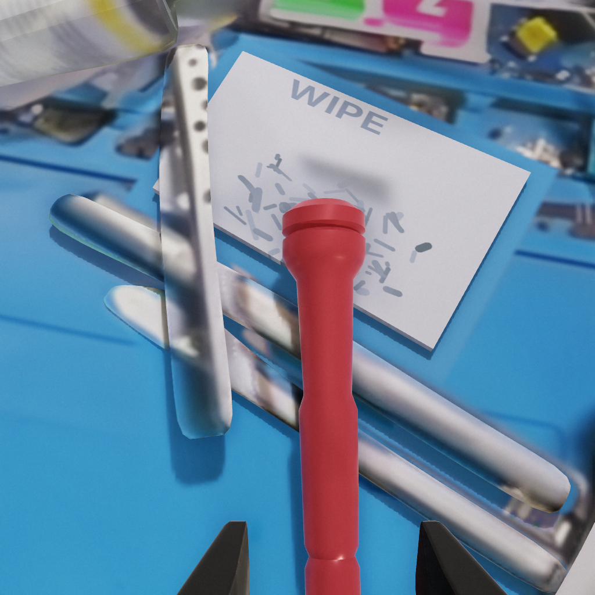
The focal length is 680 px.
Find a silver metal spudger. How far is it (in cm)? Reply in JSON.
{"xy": [187, 158], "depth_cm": 15.0}
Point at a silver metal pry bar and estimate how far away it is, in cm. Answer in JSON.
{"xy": [477, 454], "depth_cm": 13.0}
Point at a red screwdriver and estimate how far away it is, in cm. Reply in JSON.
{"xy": [328, 482], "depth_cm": 12.0}
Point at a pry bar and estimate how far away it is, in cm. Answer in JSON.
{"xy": [418, 487], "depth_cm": 13.0}
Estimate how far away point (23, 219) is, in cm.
15.3
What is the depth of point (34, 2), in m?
0.140
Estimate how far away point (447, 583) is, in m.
0.085
